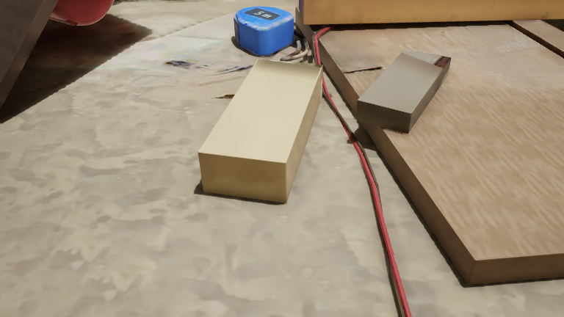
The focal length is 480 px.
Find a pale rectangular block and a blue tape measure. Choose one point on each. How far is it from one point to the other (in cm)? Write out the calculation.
Pale rectangular block: at (278, 99), depth ≈ 37.2 cm
Blue tape measure: at (260, 35), depth ≈ 50.6 cm
Difference in the image plane ≈ 8.6 cm
Depth difference = 50.6 − 37.2 = 13.4 cm
Distance = √(difference in the image plane² + depth difference²) = √(8.6² + 13.4²) = 15.9 cm
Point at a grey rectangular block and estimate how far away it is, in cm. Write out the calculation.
Pixel: (408, 87)
Edge pixels: (381, 74), (427, 104)
Size in pixels = √((427 − 381)² + (104 − 74)²) = 55 px
True size ≈ 4.4 cm
Depth = focal length × true size / size in pixels = 480 × 4.4 / 55 = 38.4 cm
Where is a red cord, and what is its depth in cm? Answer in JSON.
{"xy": [374, 186], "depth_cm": 33.0}
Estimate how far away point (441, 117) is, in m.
0.37
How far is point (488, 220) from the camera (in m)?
0.28
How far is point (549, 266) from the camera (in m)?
0.26
